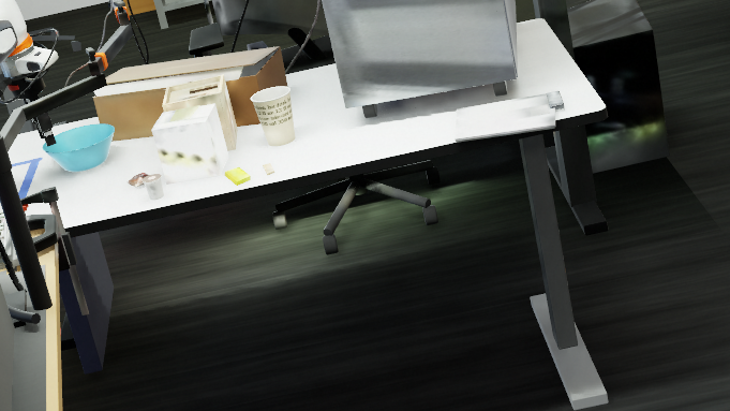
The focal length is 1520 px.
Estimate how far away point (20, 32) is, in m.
3.328
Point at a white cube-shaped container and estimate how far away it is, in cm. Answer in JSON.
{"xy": [184, 147], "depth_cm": 333.6}
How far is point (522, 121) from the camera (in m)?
3.233
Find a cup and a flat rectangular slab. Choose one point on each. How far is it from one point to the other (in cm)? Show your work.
Cup: at (266, 103), depth ≈ 339.8 cm
Flat rectangular slab: at (510, 121), depth ≈ 324.8 cm
Offset in the image plane ≈ 52.8 cm
Depth offset = 339.8 − 324.8 = 15.0 cm
Total distance = √(offset in the image plane² + depth offset²) = √(52.8² + 15.0²) = 54.9 cm
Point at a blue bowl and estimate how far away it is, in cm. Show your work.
Location: (74, 158)
Edges: (52, 158), (112, 138)
Span in the image = √((112 − 52)² + (158 − 138)²) = 63 px
Physical span ≈ 14.7 cm
Depth = focal length × physical span ÷ span in the image = 1520 × 14.7 ÷ 63 = 354.7 cm
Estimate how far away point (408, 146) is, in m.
3.270
